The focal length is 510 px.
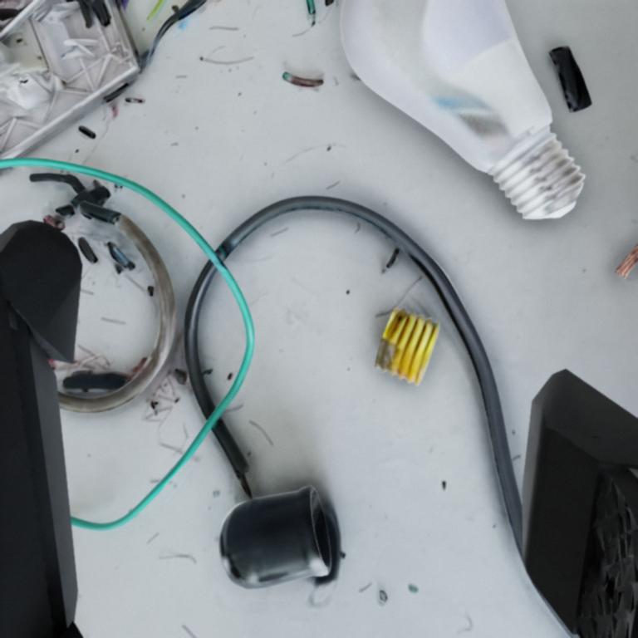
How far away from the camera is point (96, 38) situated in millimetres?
266

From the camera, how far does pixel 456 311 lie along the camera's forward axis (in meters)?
0.21

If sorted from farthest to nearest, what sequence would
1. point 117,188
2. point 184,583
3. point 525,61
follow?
point 117,188
point 184,583
point 525,61

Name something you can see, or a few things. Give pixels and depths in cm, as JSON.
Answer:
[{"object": "white light bulb", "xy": [428, 52], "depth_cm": 18.0}, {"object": "yellow ribbed cylinder", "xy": [409, 341], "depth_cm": 19.7}, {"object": "black cylindrical cup", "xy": [296, 522], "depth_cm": 19.4}, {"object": "black power cord", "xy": [507, 481], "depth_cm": 19.8}, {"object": "black bent strip", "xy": [40, 177], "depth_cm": 27.0}, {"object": "beige cable", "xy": [164, 336], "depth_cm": 23.2}]

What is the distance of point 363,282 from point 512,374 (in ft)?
0.24

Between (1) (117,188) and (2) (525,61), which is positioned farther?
(1) (117,188)

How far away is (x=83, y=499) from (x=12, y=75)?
0.21 m

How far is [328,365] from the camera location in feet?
0.75

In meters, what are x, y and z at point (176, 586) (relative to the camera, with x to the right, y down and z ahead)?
(-0.066, 0.124, 0.237)

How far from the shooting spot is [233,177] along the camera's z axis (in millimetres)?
248

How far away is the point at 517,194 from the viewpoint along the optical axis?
0.20 m

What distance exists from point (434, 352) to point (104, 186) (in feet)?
0.60

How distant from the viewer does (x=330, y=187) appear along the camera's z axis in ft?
0.78

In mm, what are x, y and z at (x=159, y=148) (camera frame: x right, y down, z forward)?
(-80, -86, 259)

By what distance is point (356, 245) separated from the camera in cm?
23.1

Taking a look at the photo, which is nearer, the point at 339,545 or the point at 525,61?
the point at 525,61

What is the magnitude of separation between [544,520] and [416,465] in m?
0.16

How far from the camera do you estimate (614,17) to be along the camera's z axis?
8.46 inches
